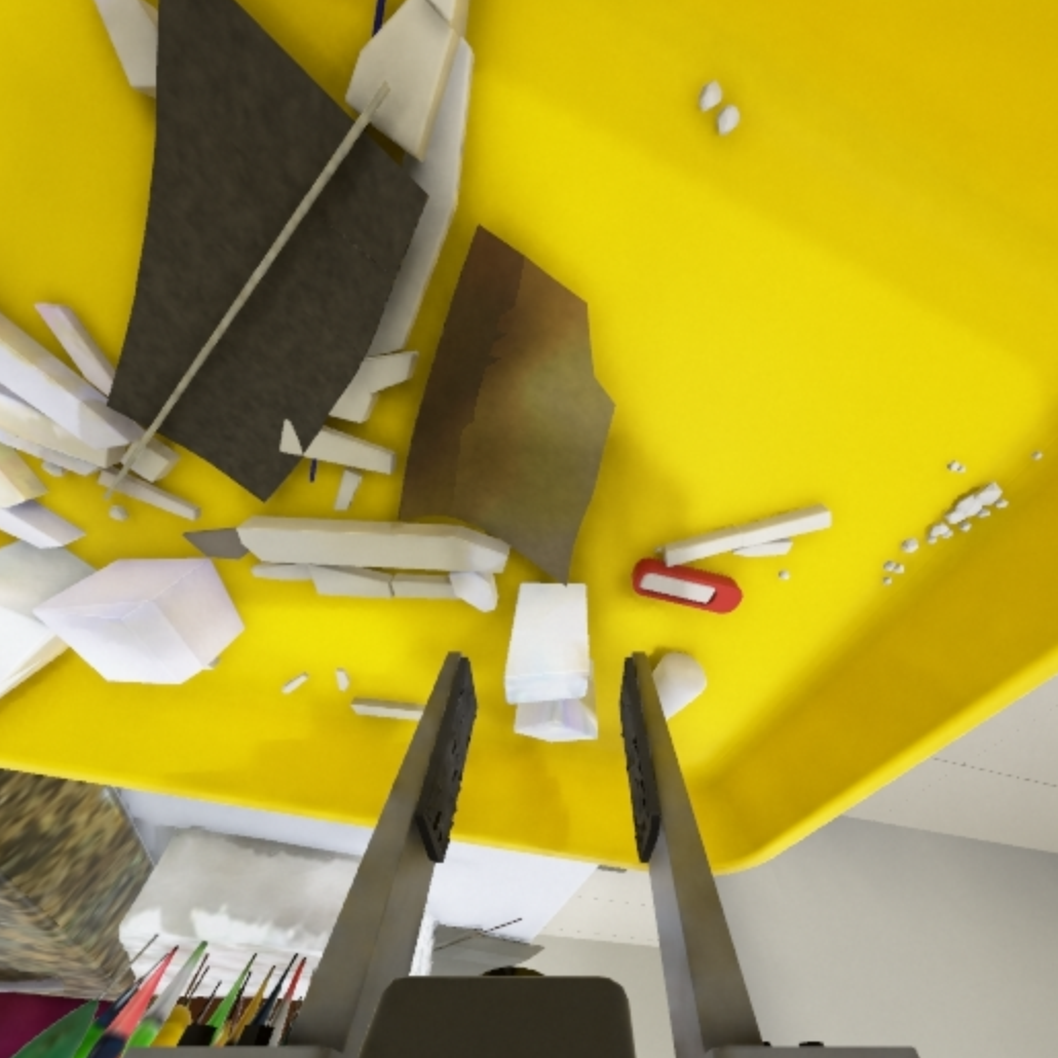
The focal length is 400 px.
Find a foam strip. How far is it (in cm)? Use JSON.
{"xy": [693, 549], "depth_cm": 12.8}
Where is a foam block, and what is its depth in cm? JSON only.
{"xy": [161, 639], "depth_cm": 12.4}
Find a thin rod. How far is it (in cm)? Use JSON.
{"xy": [148, 434], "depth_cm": 10.6}
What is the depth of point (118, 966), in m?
0.27
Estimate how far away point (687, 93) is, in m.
0.08
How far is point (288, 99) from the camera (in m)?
0.07
